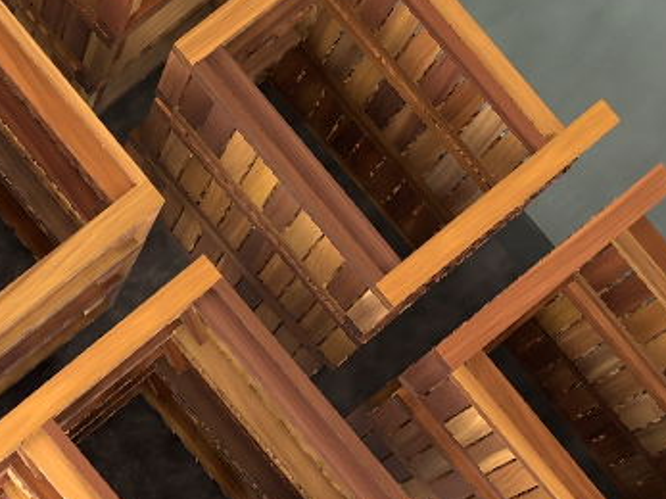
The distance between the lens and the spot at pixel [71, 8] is 4.46 m.
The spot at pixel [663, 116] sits 5.18 m from the camera.
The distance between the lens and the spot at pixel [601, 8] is 5.20 m.
